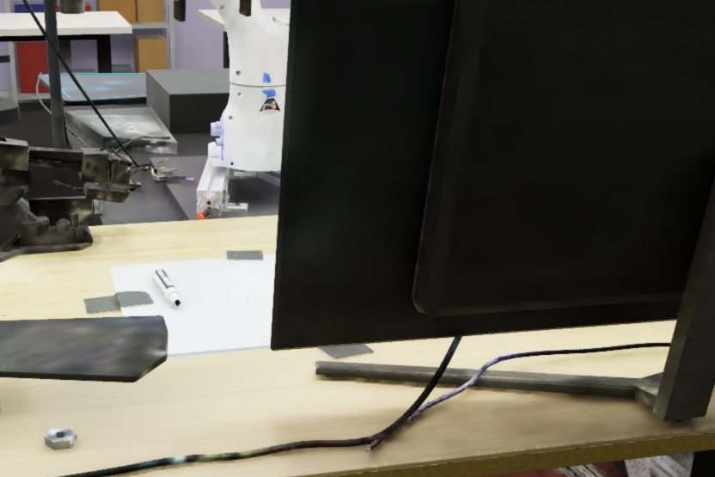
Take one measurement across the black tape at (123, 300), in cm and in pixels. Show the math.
Physical size ≈ 7.8 cm
Edge pixels: (85, 307), (149, 295)
Apparent size = √((149 - 85)² + (307 - 295)²) = 65 px
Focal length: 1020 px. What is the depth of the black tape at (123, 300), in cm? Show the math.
Distance = focal length × physical size / apparent size = 1020 × 7.8 / 65 = 122.4 cm
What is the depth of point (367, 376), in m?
1.005
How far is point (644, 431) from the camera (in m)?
0.915
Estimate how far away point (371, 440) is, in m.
0.888
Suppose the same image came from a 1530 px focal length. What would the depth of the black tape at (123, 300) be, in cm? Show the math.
Distance = focal length × physical size / apparent size = 1530 × 7.8 / 65 = 183.6 cm
